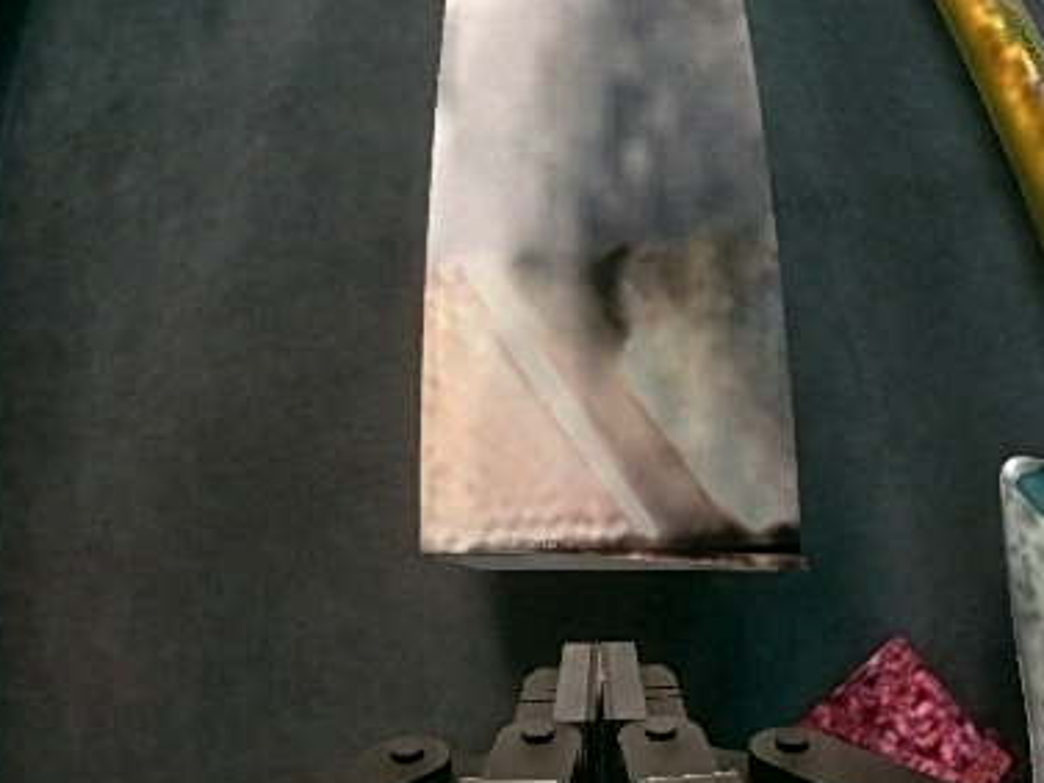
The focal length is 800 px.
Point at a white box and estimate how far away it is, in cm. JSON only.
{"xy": [602, 76], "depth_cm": 19.1}
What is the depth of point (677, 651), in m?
0.276
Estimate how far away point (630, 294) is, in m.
0.183
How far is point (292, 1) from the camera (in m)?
0.313
